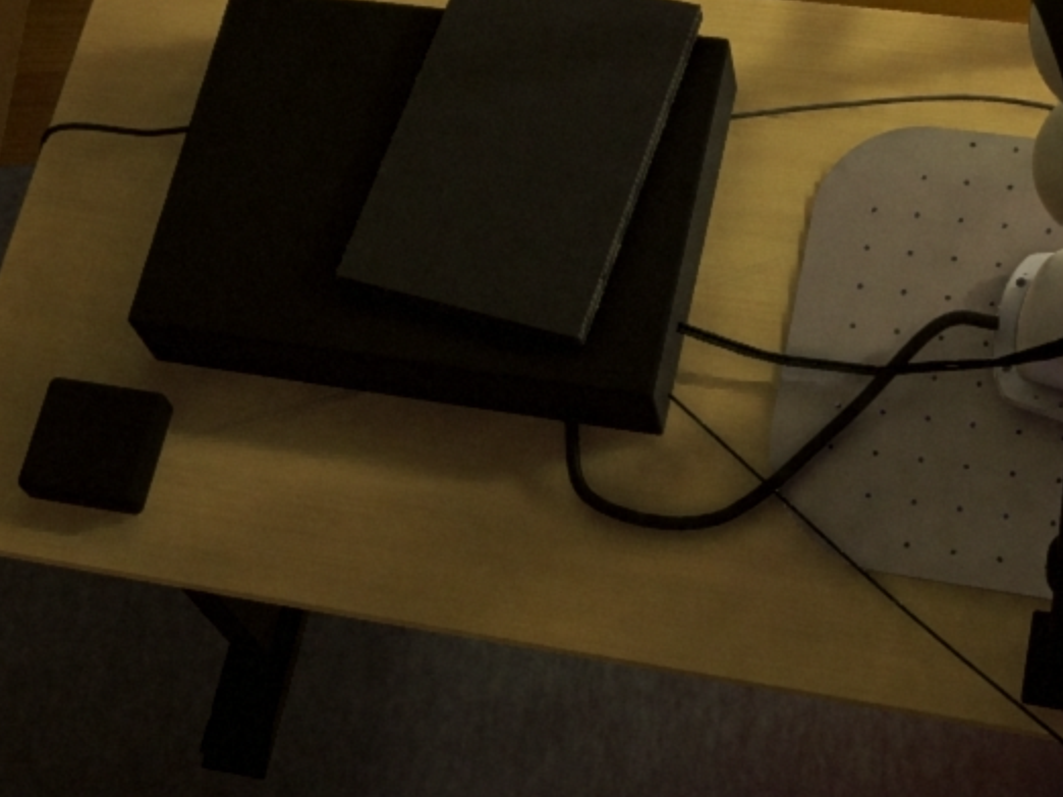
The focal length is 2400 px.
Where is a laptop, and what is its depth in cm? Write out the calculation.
Pixel: (530, 170)
Edges: (405, 102), (641, 189)
Size in the image = sqrt((641 - 405)^2 + (189 - 102)^2) = 252 px
Actual size: about 23.5 cm
Depth = focal length * actual size / size in the image = 2400 * 23.5 / 252 = 223.8 cm
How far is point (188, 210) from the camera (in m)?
2.17
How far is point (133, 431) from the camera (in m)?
2.15
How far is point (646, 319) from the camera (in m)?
2.05
